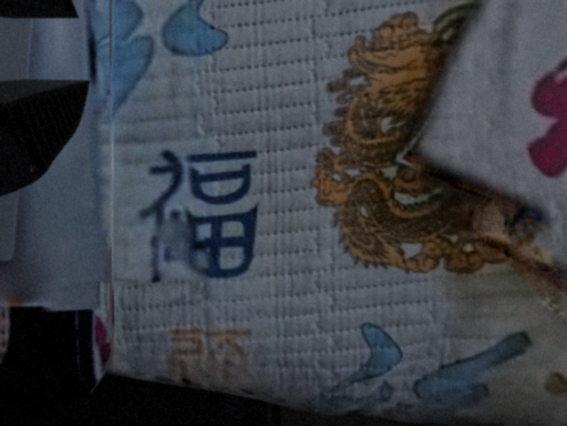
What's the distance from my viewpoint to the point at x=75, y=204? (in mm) Somewhere near 291 mm.
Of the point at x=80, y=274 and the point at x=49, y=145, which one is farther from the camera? That's the point at x=80, y=274.
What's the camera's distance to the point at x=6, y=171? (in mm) The camera is 130 mm from the point at x=6, y=171.
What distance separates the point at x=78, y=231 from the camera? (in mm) Roughly 291 mm.
